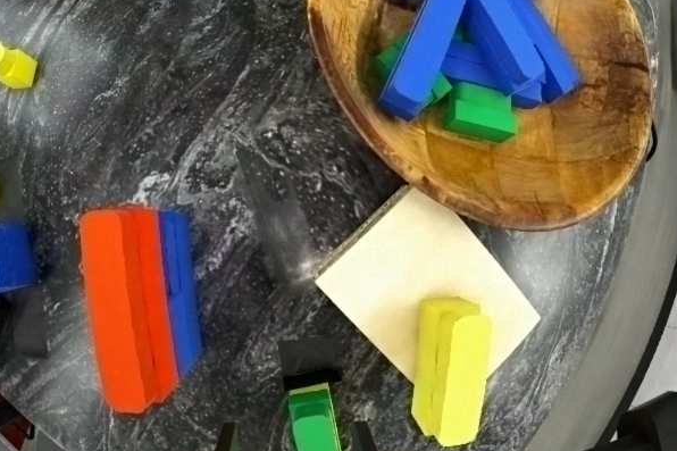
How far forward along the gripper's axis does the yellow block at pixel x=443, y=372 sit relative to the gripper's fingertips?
It's 5.4 centimeters.
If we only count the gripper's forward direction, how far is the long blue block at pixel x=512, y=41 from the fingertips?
Still 9.8 centimeters.
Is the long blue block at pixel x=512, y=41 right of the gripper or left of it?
The long blue block at pixel x=512, y=41? right.
